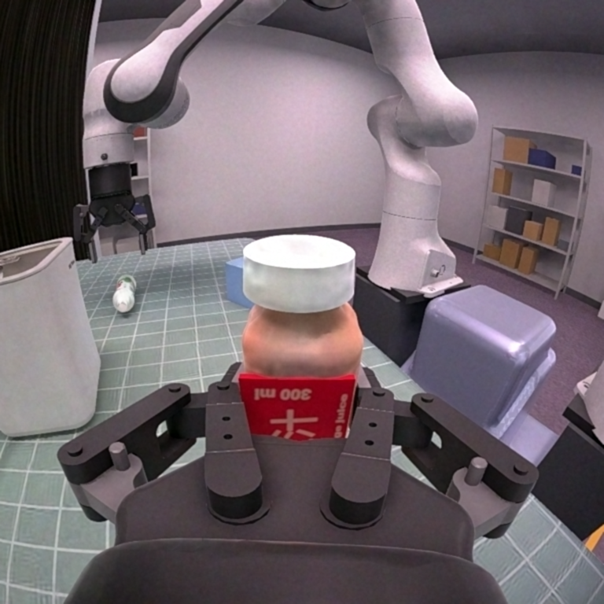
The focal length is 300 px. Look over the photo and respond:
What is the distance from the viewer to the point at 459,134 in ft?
1.258

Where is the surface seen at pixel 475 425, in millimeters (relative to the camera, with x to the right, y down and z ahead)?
(58, 41, 83)

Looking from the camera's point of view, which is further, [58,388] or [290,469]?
[58,388]

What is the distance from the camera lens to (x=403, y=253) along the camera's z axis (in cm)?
53.4

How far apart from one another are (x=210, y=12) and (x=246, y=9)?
2.65 inches

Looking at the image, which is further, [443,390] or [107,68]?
[443,390]

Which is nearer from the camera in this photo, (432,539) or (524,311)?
(432,539)

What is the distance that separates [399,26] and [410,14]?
0.037 m

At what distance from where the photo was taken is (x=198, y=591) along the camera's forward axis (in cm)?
1.7

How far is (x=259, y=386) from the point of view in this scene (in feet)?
0.348

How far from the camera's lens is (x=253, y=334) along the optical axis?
10.6 cm

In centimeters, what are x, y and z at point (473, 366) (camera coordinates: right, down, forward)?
(26.6, 10.1, 41.1)

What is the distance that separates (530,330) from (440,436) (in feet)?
1.408

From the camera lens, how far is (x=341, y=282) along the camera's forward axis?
0.098m

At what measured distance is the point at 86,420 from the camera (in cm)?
22.9

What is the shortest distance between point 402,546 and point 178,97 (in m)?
0.475

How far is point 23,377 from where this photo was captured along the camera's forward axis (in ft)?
0.582
